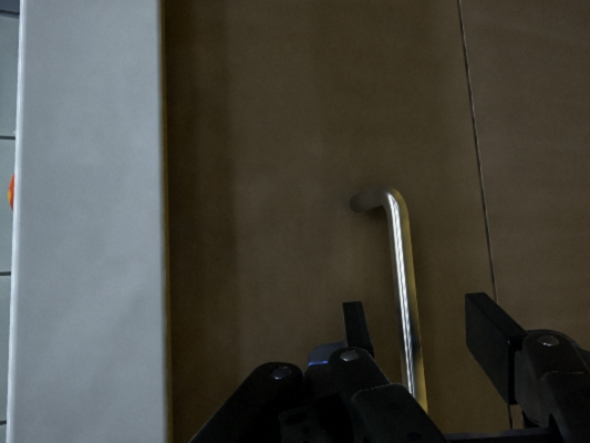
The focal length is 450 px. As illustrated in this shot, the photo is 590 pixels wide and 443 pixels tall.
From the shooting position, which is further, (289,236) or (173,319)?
(289,236)

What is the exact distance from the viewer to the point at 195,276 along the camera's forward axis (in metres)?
0.166

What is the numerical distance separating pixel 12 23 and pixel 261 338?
2.530ft

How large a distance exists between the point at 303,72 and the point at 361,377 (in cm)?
13.8

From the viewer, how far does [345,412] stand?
4.45 inches

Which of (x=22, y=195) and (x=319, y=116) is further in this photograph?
(x=319, y=116)

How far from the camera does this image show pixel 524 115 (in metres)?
0.248

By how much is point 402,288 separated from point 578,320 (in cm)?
14.2

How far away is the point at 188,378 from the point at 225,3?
14.9 centimetres

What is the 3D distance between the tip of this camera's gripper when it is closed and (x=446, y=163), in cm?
9.3

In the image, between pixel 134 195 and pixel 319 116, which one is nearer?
pixel 134 195

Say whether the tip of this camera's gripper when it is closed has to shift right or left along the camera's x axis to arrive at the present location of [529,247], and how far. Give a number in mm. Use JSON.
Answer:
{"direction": "right", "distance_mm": 81}

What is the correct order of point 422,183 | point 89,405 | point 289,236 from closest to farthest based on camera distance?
point 89,405 < point 289,236 < point 422,183

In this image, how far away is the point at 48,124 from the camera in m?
0.126

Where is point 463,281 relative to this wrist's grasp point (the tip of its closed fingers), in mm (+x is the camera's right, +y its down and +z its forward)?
(38, -8, 49)

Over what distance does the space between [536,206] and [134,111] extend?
0.209 m

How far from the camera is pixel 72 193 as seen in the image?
125mm

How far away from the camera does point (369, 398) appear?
9.1 cm

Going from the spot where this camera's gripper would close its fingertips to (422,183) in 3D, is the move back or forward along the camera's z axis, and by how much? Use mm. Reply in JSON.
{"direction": "forward", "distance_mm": 49}

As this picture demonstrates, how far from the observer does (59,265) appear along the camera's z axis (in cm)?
12.1

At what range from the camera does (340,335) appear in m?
0.184

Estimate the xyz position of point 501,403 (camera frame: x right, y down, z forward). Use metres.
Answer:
(0.099, 0.087, 0.210)

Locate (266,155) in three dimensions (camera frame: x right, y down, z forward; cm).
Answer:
(-1.2, -2.7, 18.4)

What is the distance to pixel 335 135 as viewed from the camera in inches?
7.81

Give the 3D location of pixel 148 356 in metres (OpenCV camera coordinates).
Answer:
(-0.040, 0.037, 0.126)

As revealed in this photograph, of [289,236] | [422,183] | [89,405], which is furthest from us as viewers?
[422,183]
